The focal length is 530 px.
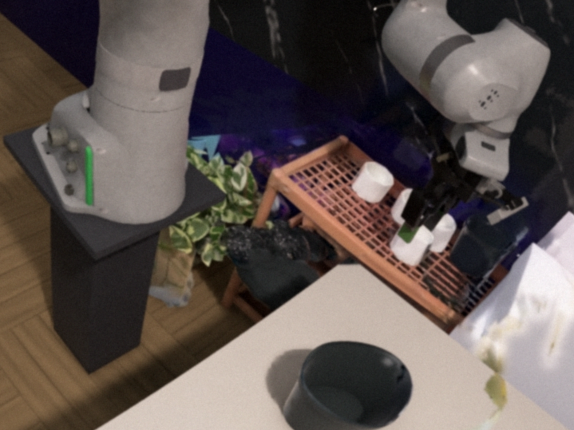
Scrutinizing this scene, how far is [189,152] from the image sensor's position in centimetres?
117.7

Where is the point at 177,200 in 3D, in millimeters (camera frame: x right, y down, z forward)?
(-130, -16, 617)

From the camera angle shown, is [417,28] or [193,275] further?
[193,275]

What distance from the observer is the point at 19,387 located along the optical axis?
77.0cm

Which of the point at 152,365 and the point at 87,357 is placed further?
the point at 152,365

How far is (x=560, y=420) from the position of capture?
1.973 feet

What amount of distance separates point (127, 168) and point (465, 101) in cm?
37.6

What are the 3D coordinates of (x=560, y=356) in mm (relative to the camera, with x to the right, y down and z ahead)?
(346, 186, 595)

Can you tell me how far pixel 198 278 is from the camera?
3.542ft

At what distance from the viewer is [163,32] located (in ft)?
1.422

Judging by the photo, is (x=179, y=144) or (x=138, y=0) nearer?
(x=138, y=0)

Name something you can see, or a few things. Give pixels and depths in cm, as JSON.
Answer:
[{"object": "small white pot", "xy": [371, 189], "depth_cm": 88.6}, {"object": "black plastic pot", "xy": [370, 385], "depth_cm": 48.0}, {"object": "dark pot", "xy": [490, 240], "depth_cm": 85.9}]

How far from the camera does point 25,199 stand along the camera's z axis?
107.6cm

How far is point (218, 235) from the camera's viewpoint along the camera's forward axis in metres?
0.963

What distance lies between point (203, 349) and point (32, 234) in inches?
16.99

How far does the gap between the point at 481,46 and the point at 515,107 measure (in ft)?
0.341

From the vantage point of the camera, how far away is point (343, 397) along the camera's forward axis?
0.491 meters

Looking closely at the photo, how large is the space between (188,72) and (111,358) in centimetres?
57.3
